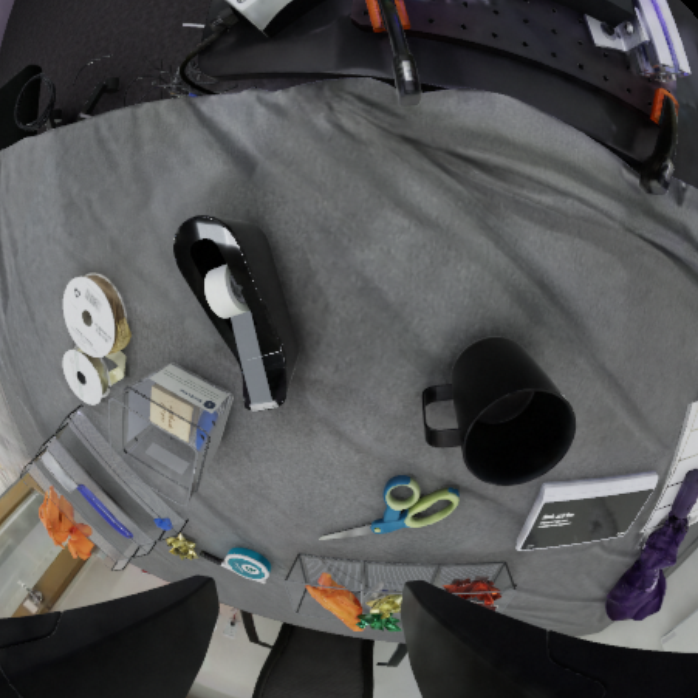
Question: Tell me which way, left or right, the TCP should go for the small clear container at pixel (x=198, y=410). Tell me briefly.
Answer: left

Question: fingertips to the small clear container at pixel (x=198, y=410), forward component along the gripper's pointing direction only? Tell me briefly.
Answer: 240mm ahead.

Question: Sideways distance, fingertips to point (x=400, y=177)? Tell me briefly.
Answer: Maybe 60mm right.

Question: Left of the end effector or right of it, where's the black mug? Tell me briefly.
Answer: The black mug? right.

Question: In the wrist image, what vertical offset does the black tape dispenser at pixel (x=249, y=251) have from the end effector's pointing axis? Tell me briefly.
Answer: Estimate: 126mm up.

